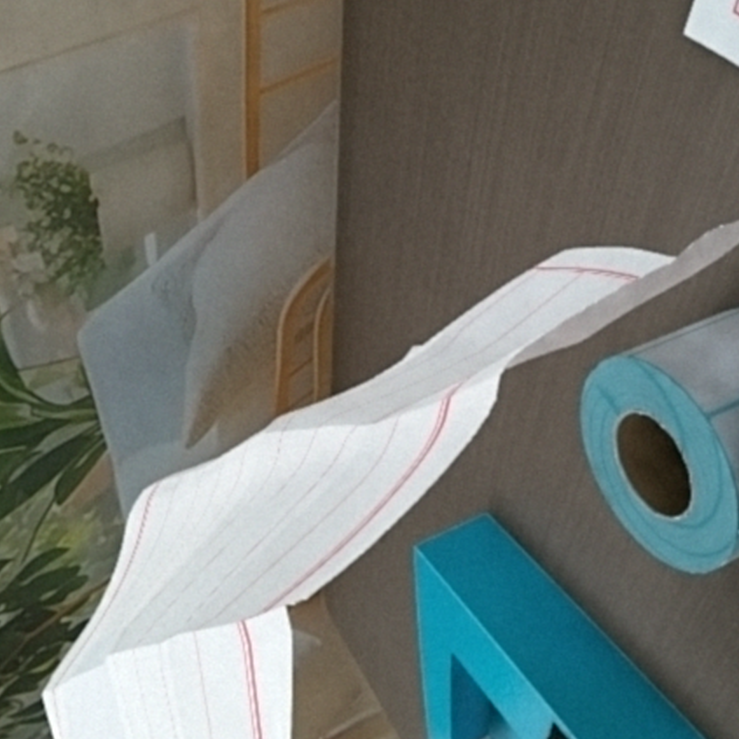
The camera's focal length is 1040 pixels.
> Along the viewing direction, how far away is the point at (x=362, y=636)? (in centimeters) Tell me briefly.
Approximately 107.4 cm.
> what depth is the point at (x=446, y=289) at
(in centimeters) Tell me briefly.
Close to 64.3 cm.
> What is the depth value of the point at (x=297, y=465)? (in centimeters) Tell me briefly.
The camera is 23.7 cm from the point at (x=297, y=465).
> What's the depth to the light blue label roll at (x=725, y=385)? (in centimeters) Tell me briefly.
I'd say 37.1 cm.
